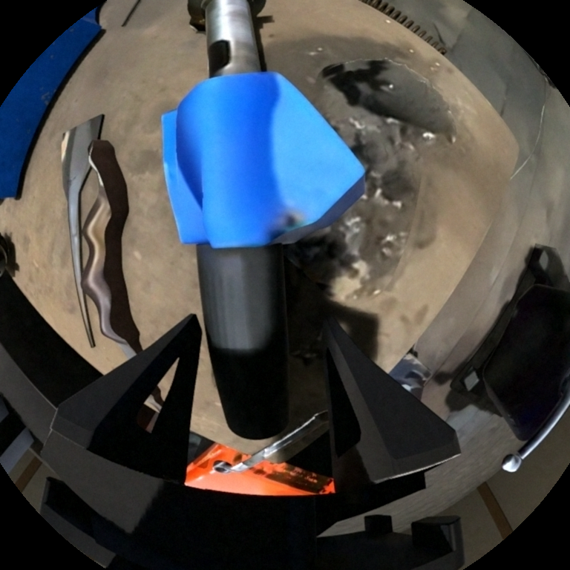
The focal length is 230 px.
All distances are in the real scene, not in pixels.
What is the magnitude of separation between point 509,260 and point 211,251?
23.27 inches

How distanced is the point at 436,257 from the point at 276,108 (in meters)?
0.13

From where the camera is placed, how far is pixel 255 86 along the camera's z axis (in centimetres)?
6.4

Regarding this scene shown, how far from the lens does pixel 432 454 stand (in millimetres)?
32

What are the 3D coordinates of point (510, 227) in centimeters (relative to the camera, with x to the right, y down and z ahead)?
(49.4, -12.6, 32.2)

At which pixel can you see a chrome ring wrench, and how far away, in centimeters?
(264, 453), 17.7 centimeters

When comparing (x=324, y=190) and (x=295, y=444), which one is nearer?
(x=324, y=190)

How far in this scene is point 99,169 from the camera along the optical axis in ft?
0.32

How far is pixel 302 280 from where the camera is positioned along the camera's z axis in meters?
0.14

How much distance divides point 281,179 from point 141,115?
0.12 meters

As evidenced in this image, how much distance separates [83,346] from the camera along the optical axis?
0.504 ft

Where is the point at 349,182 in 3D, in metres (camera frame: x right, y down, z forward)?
(0.025, -0.039, 0.080)

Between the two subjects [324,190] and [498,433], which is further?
[498,433]

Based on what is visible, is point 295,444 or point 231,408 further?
point 295,444

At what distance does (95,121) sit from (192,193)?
5.12 inches

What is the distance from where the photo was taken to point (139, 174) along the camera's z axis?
11.6 centimetres

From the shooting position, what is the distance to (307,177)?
0.08 m

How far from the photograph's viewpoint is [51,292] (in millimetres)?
139
